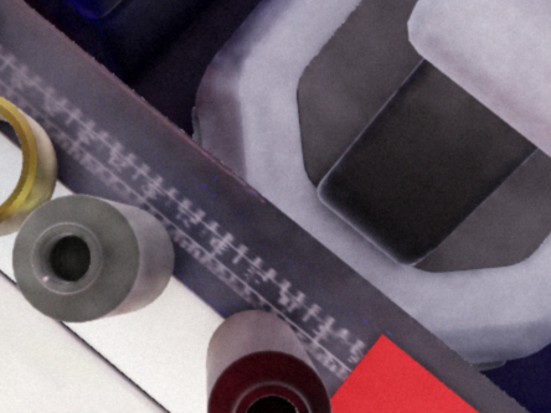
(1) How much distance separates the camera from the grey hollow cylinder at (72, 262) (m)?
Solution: Close to 0.322 meters.
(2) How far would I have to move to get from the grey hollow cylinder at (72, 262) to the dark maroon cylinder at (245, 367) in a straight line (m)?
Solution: Straight line: 0.087 meters.
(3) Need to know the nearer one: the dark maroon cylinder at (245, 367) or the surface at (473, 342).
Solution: It looks like the dark maroon cylinder at (245, 367) is nearer.
